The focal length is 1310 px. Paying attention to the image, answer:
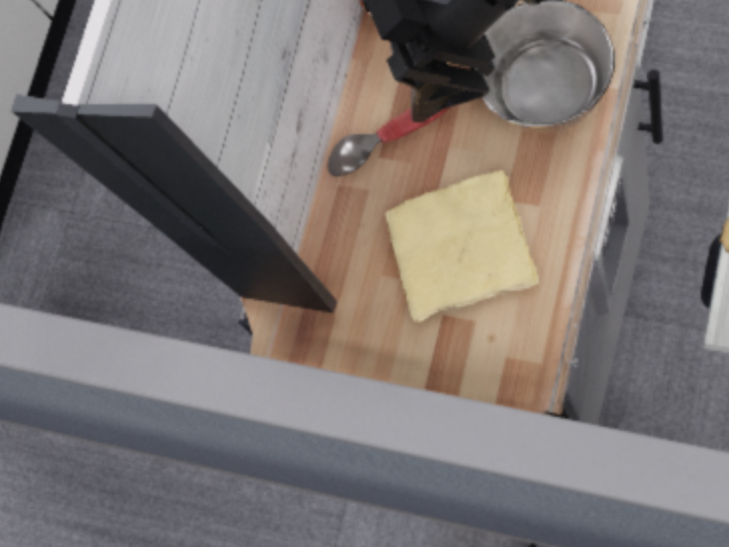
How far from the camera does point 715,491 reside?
792 mm

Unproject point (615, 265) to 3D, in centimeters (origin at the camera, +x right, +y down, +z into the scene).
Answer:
(26.9, -0.9, 139.0)

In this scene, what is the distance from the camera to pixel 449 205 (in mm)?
1126

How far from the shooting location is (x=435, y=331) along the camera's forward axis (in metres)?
1.11

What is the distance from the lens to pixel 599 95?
42.59 inches

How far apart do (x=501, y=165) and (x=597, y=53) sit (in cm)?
12.8

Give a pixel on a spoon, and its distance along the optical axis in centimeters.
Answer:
[355,145], 115.5 centimeters

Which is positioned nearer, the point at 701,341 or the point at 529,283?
the point at 529,283

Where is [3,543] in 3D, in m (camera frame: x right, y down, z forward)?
(-0.482, 0.362, 1.797)

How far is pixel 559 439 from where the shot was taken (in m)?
0.82

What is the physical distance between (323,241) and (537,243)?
0.19m

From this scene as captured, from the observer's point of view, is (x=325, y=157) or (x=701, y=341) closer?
(x=325, y=157)

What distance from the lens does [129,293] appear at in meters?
1.86

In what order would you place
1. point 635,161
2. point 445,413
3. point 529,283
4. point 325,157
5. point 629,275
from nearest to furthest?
point 445,413, point 529,283, point 325,157, point 635,161, point 629,275

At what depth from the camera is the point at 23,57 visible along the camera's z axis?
6.160 ft

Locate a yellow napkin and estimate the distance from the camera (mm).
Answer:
[459, 261], 1113 mm

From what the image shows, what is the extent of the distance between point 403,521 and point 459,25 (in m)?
0.84

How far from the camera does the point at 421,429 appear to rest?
2.779 feet

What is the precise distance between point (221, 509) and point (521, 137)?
0.80 meters
